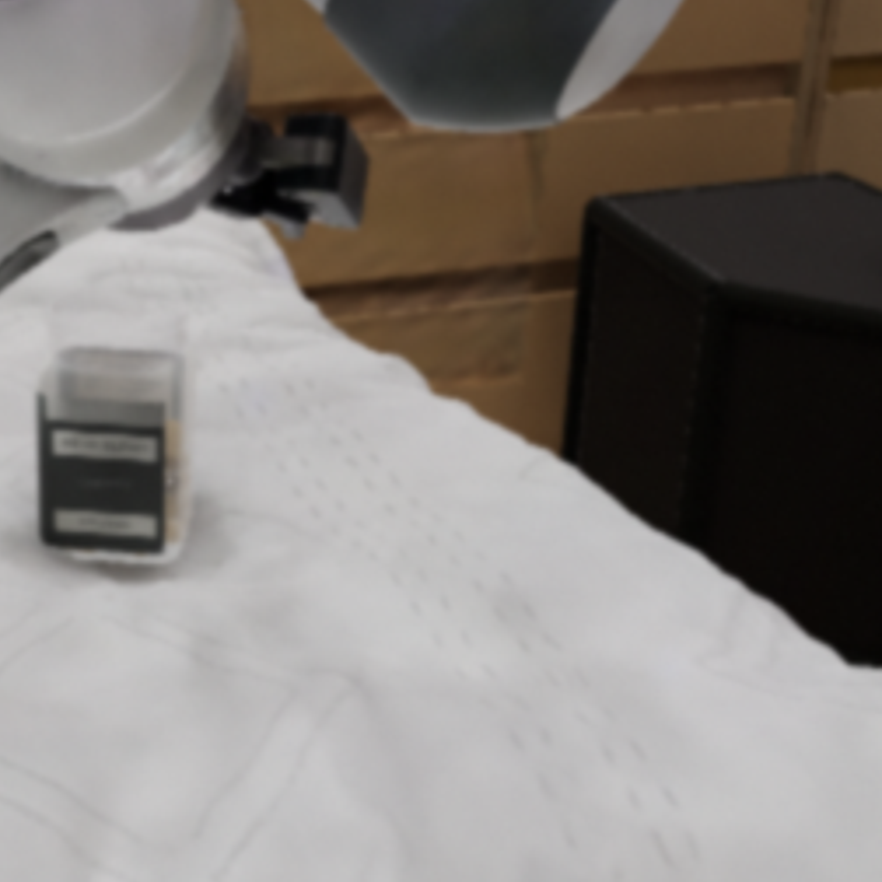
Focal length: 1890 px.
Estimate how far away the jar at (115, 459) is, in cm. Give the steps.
True span: about 12.6 cm
Endpoints: (115, 284), (115, 559)
Span in pixels = 559 - 284 = 275 px
Distance = focal length * true span / span in pixels = 1890 * 12.6 / 275 = 86.6 cm
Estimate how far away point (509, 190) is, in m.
2.419
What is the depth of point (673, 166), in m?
2.476
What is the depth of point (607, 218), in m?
2.274
